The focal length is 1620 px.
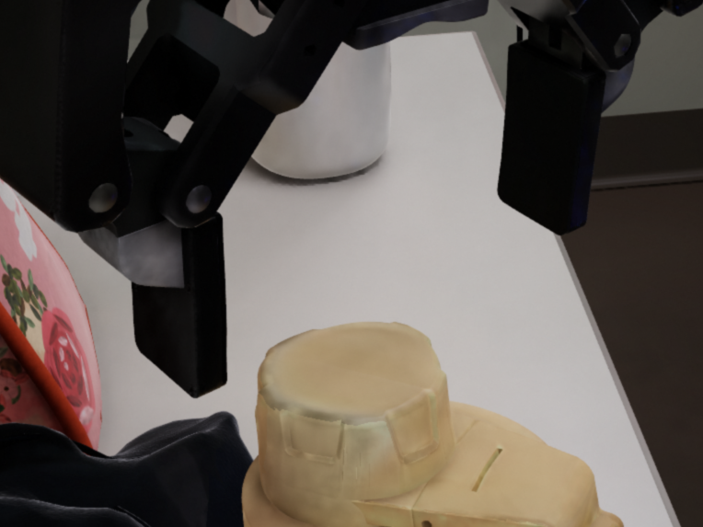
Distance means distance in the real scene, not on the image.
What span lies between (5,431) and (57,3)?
45.5 centimetres

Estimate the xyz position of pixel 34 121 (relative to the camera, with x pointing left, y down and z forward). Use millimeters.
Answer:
(48, -22, 247)

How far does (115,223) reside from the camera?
265 millimetres

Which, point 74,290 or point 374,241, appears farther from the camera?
point 374,241

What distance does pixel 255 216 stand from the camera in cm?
100.7

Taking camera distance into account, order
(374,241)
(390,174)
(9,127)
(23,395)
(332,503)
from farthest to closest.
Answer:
(390,174) → (374,241) → (23,395) → (332,503) → (9,127)

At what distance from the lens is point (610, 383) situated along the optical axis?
31.93 inches

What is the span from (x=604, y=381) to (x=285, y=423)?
1.670ft

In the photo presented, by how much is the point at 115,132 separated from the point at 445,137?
0.859 m

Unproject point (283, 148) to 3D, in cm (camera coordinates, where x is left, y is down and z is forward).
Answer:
(4.3, -7.3, 103.1)

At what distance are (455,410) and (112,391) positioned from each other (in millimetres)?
492

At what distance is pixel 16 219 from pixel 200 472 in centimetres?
17.2

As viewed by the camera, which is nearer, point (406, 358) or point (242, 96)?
point (242, 96)

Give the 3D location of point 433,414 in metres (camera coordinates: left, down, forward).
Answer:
(-0.017, 0.031, 0.328)

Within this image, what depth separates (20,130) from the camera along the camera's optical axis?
251mm

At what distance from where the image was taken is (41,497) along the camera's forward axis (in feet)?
2.102

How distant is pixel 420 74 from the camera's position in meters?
1.209

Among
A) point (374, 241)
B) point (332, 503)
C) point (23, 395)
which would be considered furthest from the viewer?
point (374, 241)

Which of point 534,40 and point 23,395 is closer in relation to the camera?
point 534,40

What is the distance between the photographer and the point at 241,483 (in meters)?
0.686

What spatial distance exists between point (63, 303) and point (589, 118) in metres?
0.504

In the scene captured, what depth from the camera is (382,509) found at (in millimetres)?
323

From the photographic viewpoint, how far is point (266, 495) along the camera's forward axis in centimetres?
33.7
